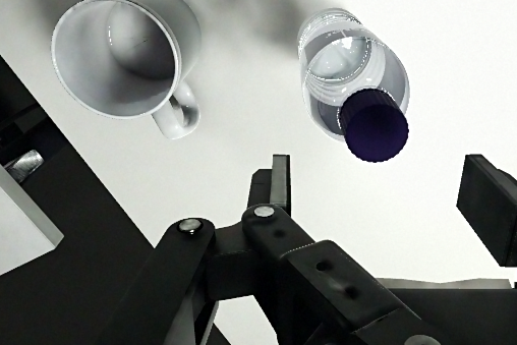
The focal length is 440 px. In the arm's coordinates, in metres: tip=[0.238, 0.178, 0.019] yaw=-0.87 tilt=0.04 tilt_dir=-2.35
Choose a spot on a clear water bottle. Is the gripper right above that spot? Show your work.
Clear water bottle: pixel (352, 50)
Going straight down, the gripper lands at: (359, 138)
Gap right in the picture ≈ 0.002 m
Gap up in the picture ≈ 0.030 m
Picture right, in the arm's axes = (cos(yaw), sin(yaw)) = (cos(-0.87), sin(-0.87)) = (0.645, -0.764)
Picture up, in the arm's axes = (-sin(yaw), cos(yaw)) = (0.764, 0.645)
Move = gap right · picture right + gap up · picture up = 0.002 · (0.645, -0.764) + 0.030 · (0.764, 0.645) = (0.024, 0.018) m
New position = tip + move = (0.238, 0.178) + (0.024, 0.018) = (0.262, 0.196) m
Length of the move = √(0.024² + 0.018²) = 0.030 m
Lined up (within 0.02 m)? 0.030 ≥ 0.02, so no
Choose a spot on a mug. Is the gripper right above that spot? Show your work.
Mug: pixel (145, 57)
Going straight down, the gripper lands at: (359, 138)
Gap right in the picture ≈ -0.162 m
Gap up in the picture ≈ -0.015 m, after correcting for the viewing angle (in raw pixels, the point is above the landing spot)
Picture right, in the arm's axes = (cos(yaw), sin(yaw)) = (cos(-0.87), sin(-0.87)) = (0.645, -0.764)
Picture up, in the arm's axes = (-sin(yaw), cos(yaw)) = (0.764, 0.645)
Move = gap right · picture right + gap up · picture up = -0.162 · (0.645, -0.764) + (-0.015) · (0.764, 0.645) = (-0.116, 0.114) m
New position = tip + move = (0.238, 0.178) + (-0.116, 0.114) = (0.122, 0.292) m
Length of the move = √((-0.116)² + 0.114²) = 0.163 m
Lined up (within 0.02 m)? 0.163 ≥ 0.02, so no
